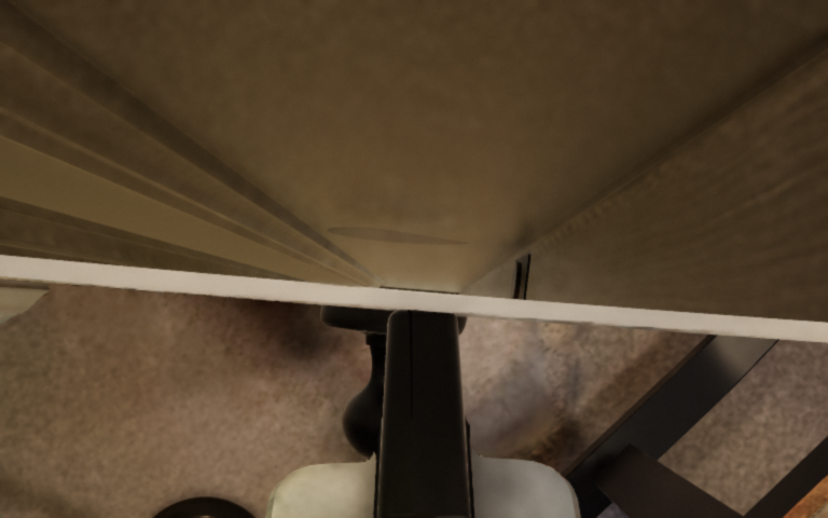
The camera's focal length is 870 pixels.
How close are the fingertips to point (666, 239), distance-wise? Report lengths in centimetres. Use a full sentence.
Distance from the claw tips to point (666, 239) is estimated at 5.5 centimetres.
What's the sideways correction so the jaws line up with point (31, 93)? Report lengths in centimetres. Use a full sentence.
For the fingers to line up with point (31, 93), the hand should shift 5.9 centimetres to the left.
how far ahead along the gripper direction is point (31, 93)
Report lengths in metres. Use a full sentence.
The axial distance from the jaws to point (31, 93) is 0.025 metres.
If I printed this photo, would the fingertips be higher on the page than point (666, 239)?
No.
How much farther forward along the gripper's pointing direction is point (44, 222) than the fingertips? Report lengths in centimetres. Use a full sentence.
The approach depth from the fingertips to point (44, 222) is about 2.4 centimetres.
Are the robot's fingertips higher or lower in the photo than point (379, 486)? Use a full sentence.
The robot's fingertips are higher in the photo.
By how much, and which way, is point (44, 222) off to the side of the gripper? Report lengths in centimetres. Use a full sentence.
I need to move sideways to line up with point (44, 222), and the move is 6.3 centimetres to the left.
